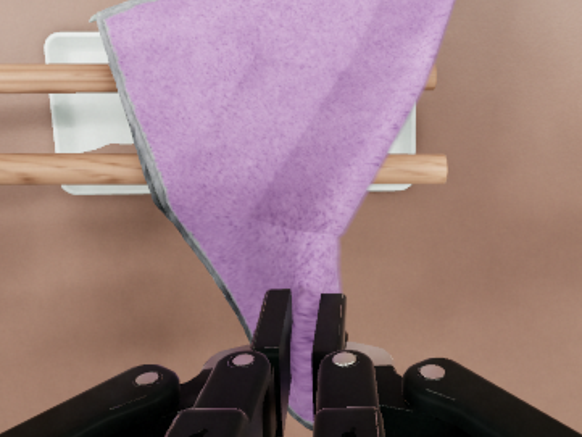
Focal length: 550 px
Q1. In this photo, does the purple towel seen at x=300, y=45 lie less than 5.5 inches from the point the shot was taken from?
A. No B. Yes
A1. A

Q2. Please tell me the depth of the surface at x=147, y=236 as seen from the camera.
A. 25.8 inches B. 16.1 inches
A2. B

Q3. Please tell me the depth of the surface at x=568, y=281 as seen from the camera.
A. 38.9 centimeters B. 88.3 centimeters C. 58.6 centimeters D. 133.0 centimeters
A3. A

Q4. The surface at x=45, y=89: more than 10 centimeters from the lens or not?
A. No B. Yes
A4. B

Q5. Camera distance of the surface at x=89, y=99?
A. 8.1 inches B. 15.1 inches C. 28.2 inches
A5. B

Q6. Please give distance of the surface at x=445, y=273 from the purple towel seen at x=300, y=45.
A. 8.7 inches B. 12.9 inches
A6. A

